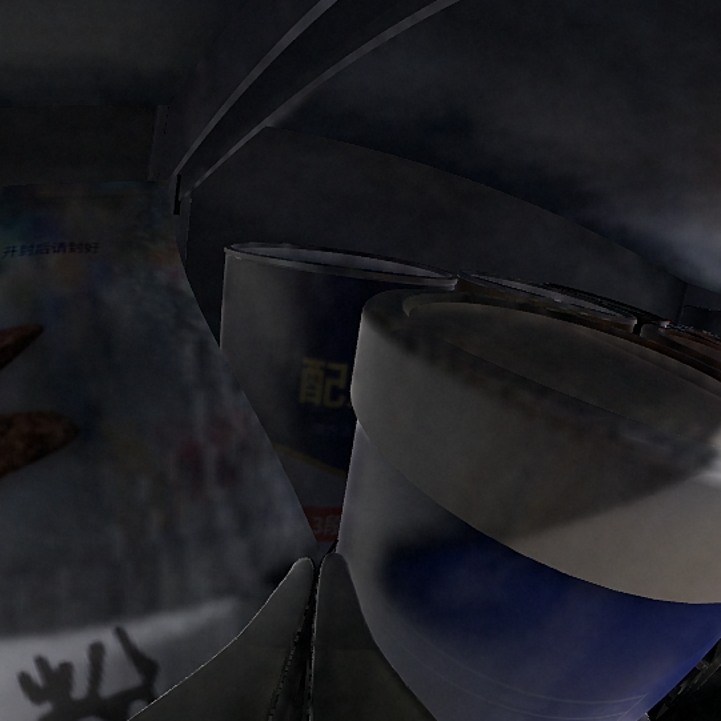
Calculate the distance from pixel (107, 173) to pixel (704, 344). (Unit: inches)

My estimate is 15.3 in.

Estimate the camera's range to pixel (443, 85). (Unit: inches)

Somewhere near 5.7 in.

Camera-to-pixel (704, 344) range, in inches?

Somewhere near 8.2 in.

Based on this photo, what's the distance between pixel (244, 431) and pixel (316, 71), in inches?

They're about 3.6 in apart.

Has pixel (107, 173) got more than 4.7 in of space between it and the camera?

Yes.

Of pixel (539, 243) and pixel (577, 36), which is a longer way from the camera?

Pixel (539, 243), by depth.

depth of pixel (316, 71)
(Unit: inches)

About 3.4 in from the camera.

